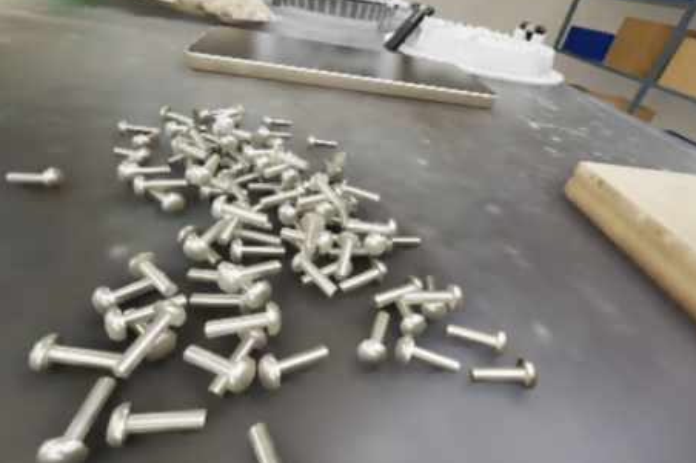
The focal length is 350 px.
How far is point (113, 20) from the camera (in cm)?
22.6
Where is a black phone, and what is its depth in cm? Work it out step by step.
Location: (419, 85)
Opposite edges: (189, 45), (484, 85)
Apparent size = √((484 − 189)² + (85 − 45)²) = 298 px
Actual size ≈ 16.8 cm
Depth = focal length × actual size ÷ apparent size = 350 × 16.8 ÷ 298 = 19.7 cm
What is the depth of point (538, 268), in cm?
9.0
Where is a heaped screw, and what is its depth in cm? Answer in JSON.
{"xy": [139, 422], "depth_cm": 4.4}
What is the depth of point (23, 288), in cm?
6.0
